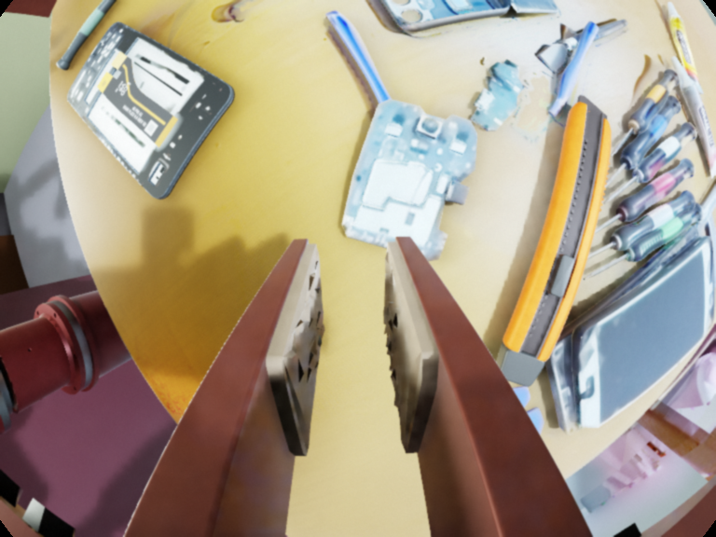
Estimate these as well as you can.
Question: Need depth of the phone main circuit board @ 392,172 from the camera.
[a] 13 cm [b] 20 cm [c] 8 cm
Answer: [a]

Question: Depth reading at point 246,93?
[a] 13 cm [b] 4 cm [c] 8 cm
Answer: [a]

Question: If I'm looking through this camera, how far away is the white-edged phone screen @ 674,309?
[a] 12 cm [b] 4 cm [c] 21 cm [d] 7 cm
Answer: [a]

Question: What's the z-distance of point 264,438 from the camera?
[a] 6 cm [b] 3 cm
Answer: [b]

